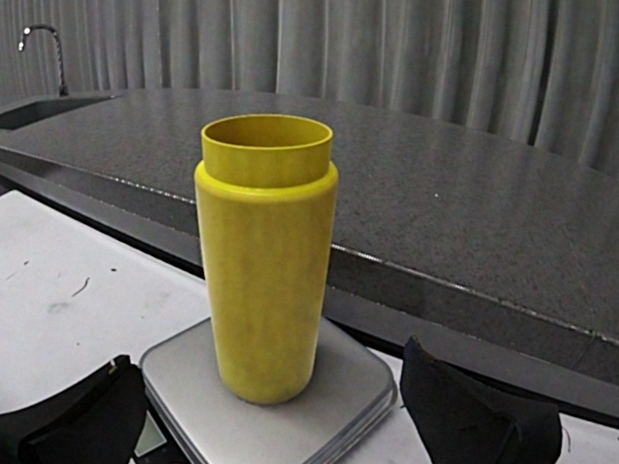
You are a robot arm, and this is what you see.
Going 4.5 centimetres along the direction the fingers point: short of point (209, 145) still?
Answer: no
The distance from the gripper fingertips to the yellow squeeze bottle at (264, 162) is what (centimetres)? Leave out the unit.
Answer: 7.8
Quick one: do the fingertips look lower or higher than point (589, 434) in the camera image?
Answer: higher
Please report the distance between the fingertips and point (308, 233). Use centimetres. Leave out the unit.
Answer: 5.7
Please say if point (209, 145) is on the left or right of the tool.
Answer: left
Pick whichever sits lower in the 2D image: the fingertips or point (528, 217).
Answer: the fingertips
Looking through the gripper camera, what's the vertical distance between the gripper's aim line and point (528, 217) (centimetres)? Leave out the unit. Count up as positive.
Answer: 3.3
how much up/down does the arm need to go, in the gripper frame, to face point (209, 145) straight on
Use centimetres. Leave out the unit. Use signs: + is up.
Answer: 8.3
